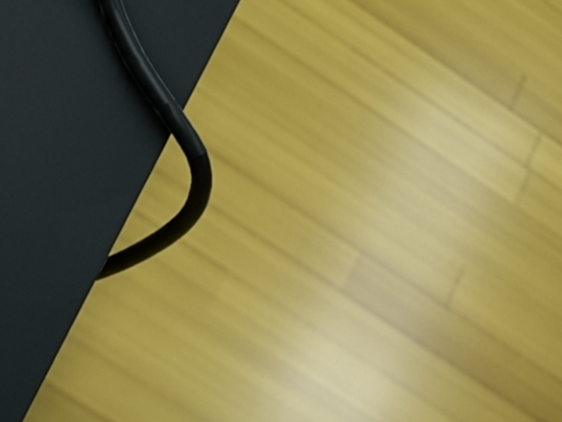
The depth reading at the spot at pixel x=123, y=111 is 1.25 meters.
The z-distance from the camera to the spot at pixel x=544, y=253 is 2.40 meters.
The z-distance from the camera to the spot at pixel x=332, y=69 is 2.35 meters.
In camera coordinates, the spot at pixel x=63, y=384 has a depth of 2.09 meters.
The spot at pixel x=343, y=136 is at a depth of 2.33 meters.
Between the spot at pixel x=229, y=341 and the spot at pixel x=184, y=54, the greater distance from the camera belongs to the spot at pixel x=229, y=341.
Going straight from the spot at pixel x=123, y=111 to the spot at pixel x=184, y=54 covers 0.06 meters.
